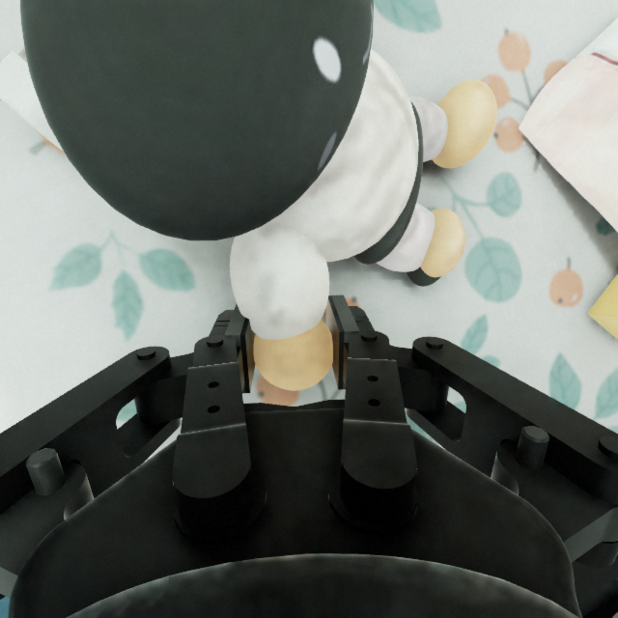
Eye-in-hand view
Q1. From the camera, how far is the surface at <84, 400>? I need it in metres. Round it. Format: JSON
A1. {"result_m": 0.09}

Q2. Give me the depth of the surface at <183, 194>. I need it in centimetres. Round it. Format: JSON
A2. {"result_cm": 8}

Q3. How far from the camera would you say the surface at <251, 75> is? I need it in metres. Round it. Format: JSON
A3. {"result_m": 0.07}

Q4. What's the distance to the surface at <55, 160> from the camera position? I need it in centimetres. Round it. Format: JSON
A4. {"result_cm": 16}

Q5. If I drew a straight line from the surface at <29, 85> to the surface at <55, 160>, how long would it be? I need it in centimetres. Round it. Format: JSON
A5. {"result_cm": 4}

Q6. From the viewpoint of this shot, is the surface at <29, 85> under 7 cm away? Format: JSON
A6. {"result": false}

